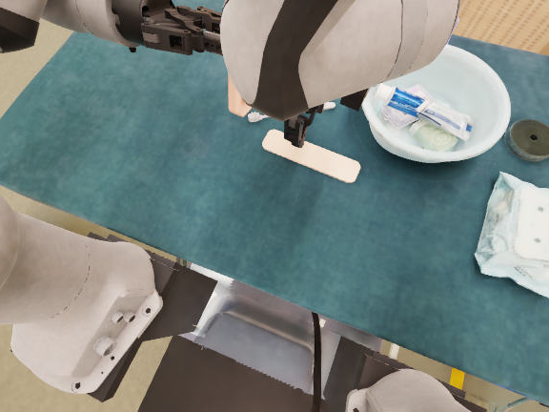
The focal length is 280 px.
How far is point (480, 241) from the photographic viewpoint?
0.478 meters

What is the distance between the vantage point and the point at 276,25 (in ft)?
0.463

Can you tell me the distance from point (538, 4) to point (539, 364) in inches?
39.32

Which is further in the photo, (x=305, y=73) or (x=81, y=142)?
(x=81, y=142)

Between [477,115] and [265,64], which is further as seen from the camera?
[477,115]

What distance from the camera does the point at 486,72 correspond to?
1.673 feet

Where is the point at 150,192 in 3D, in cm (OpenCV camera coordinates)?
(-23.9, -2.7, 55.4)

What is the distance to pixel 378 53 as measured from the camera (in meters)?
0.193

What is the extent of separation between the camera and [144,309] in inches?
17.81

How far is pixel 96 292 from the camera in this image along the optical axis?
36.1 cm

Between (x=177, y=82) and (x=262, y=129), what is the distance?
9.24 inches

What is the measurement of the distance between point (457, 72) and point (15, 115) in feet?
3.071

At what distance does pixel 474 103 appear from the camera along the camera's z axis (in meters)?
0.545

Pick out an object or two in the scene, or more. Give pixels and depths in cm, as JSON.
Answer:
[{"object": "dark round disc", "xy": [540, 144], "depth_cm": 52.3}, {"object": "wet wipes pack", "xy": [536, 216], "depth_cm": 43.9}]

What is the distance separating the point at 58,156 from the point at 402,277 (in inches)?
27.75

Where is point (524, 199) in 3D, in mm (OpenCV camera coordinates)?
(411, -10, 450)

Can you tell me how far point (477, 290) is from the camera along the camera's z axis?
0.456 metres

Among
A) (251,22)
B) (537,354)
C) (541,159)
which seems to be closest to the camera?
(251,22)
